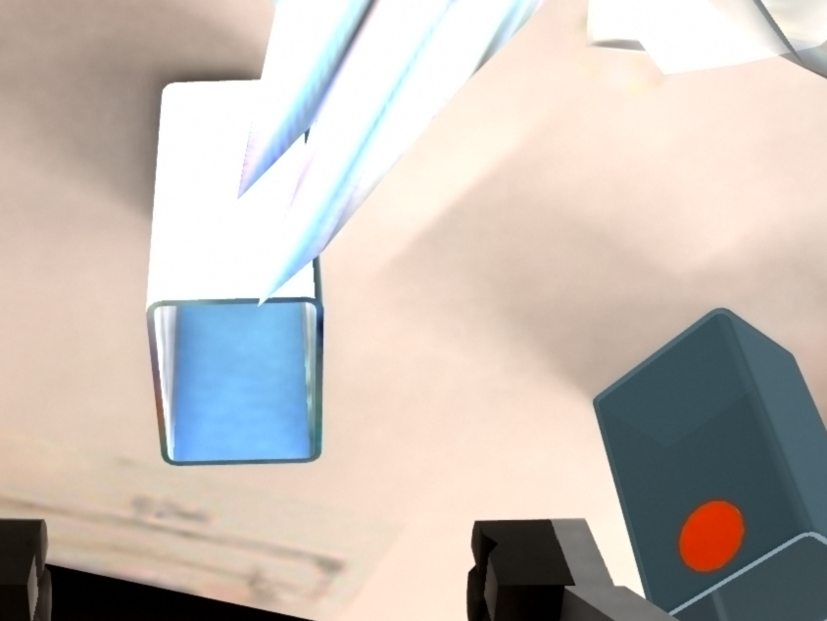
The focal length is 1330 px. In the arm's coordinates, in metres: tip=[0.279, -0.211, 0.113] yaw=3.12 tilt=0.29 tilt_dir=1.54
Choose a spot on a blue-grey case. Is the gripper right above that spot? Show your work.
Blue-grey case: pixel (742, 427)
Where the gripper would land: (255, 303)
Error right in the image ≈ 0.107 m
Error up in the image ≈ -0.064 m
Image right, in the arm's axes = (cos(yaw), sin(yaw)) = (cos(3.12), sin(3.12)) = (-1.000, 0.022)
Image up, in the arm's axes = (-sin(yaw), cos(yaw)) = (-0.022, -1.000)
Move = error right * image right + error up * image up = 0.107 * (-1.000, 0.022) + (-0.064) * (-0.022, -1.000) = (-0.106, 0.066) m
Target = tip + move = (0.279, -0.211) + (-0.106, 0.066) = (0.173, -0.145) m
Distance to move = sqrt((-0.106)^2 + 0.066^2) = 0.125 m
Lined up (within 0.02 m)? 0.125 >= 0.02, so no
